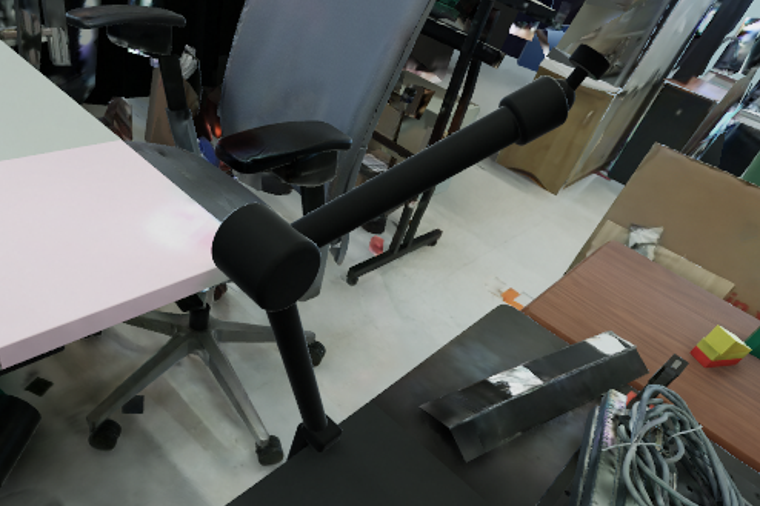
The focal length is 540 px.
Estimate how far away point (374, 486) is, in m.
0.428
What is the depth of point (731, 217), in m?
0.853
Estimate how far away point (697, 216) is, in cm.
88.0
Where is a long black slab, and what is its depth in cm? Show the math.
Location: (611, 365)
Edge pixels: (521, 364), (549, 420)
Size in the image = √((549 - 521)² + (420 - 364)²) = 63 px
True size ≈ 6.3 cm
Depth = focal length × true size / size in the image = 540 × 6.3 / 63 = 54.0 cm
